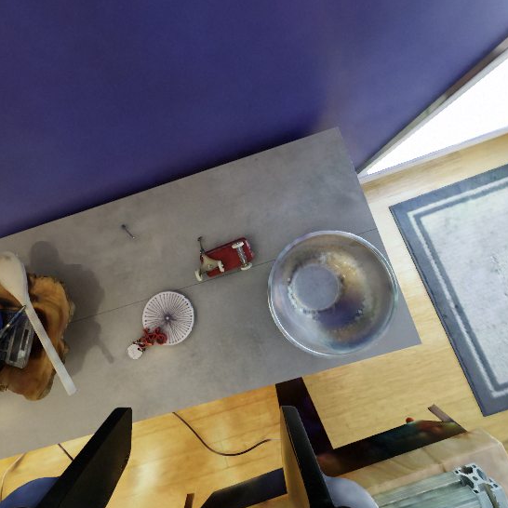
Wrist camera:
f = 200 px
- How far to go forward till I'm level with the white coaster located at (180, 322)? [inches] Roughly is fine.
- About 12 inches.
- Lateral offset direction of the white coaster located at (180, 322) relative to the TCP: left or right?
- Confirmed: left.
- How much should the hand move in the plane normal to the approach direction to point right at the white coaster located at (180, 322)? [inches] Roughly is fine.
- To line the gripper up with the white coaster located at (180, 322) in its own frame, it should move 4 inches left and 2 inches down.
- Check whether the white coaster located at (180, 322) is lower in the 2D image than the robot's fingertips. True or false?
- False.
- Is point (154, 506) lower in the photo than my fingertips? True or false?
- True.
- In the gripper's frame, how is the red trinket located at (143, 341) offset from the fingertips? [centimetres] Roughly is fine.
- You'd move 17 centimetres left, 9 centimetres down and 30 centimetres forward.
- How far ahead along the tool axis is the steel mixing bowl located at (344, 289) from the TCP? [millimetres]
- 286 millimetres more.
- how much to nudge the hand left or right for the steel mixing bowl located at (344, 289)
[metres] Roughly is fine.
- Best guess: 0.22 metres right.
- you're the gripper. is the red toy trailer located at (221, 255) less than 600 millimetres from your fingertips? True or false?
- True.
